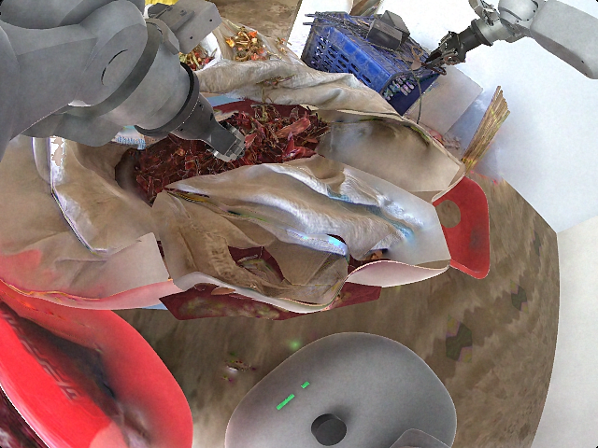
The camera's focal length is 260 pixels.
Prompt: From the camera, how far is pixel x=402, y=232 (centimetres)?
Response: 32.6

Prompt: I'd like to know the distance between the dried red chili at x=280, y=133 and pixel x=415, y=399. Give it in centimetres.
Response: 60.8

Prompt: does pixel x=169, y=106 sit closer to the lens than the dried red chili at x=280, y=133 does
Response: Yes

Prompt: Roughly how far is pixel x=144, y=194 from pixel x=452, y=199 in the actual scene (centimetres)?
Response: 114.3

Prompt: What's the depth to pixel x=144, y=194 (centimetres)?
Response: 36.3

